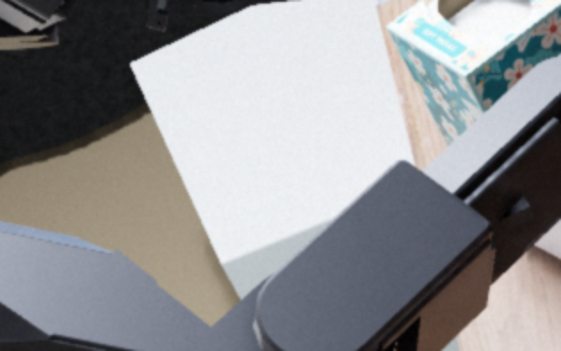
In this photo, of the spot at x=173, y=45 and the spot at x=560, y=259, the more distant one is the spot at x=173, y=45.
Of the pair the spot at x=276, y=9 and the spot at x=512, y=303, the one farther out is the spot at x=276, y=9.
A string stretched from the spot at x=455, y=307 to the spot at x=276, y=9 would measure 1.91 metres.
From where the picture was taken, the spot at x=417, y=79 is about 2.98 metres away.
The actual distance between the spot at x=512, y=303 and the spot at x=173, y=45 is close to 1.58 metres.
